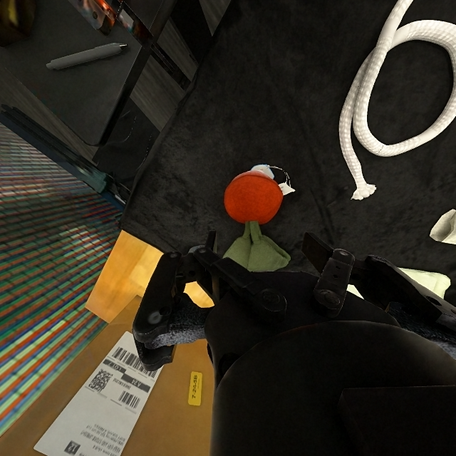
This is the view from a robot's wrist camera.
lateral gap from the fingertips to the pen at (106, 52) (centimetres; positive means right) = -20.4
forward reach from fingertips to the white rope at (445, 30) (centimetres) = 7.2
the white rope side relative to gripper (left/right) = right
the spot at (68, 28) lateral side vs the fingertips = left
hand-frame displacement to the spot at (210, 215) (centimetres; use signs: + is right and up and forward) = -6.6, -1.8, 13.1
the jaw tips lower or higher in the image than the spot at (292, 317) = higher
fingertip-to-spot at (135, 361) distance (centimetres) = 35.4
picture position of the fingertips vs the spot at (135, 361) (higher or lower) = higher
